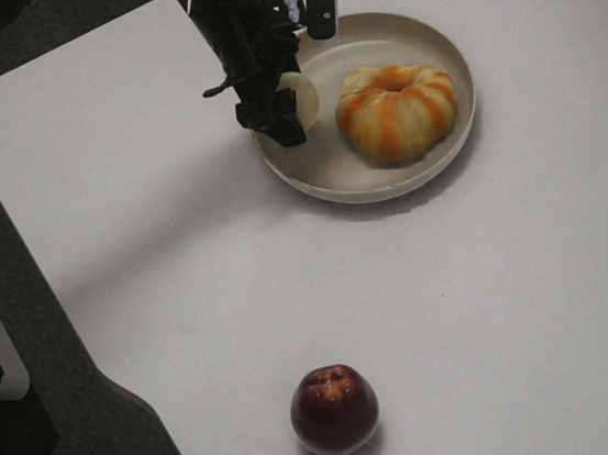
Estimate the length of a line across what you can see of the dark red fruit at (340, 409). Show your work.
Actual size ≈ 7.4 cm
Endpoints: (290, 409), (379, 409)
Size in the image = 379 - 290 = 89 px
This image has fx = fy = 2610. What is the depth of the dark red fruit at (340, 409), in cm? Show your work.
Distance from the camera = focal length × actual size / size in the image = 2610 × 7.4 / 89 = 217.0 cm
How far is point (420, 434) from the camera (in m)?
2.182
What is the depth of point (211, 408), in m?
2.225
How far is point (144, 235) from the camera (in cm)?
234.1
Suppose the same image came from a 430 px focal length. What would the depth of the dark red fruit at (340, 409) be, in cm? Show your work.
Distance from the camera = focal length × actual size / size in the image = 430 × 7.4 / 89 = 35.8 cm
